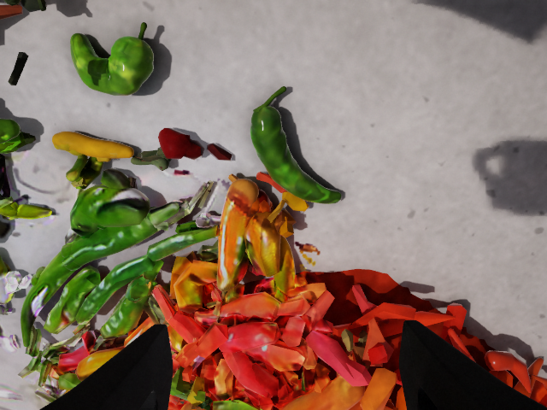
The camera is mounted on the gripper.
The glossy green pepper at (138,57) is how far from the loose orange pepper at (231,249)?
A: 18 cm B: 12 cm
A
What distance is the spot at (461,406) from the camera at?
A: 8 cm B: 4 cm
A
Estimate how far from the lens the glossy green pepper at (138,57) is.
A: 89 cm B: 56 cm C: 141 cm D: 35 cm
D
